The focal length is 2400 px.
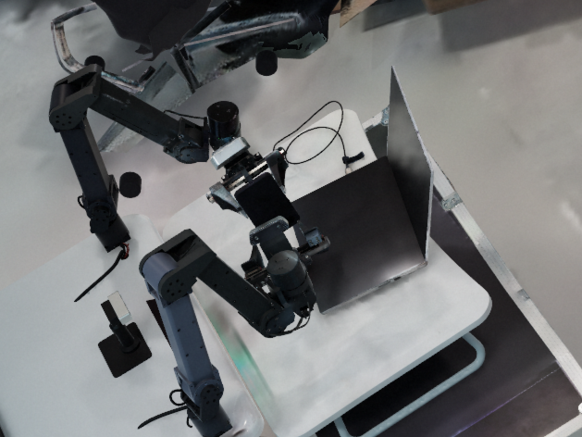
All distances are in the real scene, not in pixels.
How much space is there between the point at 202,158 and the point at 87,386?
0.49m

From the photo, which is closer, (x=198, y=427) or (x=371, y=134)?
(x=198, y=427)

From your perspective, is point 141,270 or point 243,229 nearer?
point 141,270

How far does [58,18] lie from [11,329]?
3.126ft

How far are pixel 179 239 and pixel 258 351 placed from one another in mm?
477

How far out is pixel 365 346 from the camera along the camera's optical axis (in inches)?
174.80

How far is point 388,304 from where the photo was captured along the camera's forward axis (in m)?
4.49

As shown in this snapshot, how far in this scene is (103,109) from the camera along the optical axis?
4.53 m

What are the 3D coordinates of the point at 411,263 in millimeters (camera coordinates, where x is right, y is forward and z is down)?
(226, 4503, 84)

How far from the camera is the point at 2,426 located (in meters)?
4.58

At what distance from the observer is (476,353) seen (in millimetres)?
4564

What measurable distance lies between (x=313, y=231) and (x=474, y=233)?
0.52 metres

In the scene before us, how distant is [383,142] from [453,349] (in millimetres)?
633

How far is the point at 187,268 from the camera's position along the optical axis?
13.431ft

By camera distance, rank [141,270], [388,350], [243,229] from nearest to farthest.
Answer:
[141,270], [388,350], [243,229]

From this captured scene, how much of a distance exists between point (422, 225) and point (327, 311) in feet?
0.80

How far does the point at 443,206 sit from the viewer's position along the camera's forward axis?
4856 mm

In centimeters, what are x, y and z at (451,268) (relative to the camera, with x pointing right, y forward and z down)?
(30.0, 447.4, 9.4)

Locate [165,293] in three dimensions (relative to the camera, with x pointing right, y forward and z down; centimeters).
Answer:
(-21.5, 409.4, 12.7)

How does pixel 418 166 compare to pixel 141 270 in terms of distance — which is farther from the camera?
pixel 418 166

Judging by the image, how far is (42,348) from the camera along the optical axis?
4683 millimetres

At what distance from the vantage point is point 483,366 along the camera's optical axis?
4.54 meters

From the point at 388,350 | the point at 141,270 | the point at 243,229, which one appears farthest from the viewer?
the point at 243,229
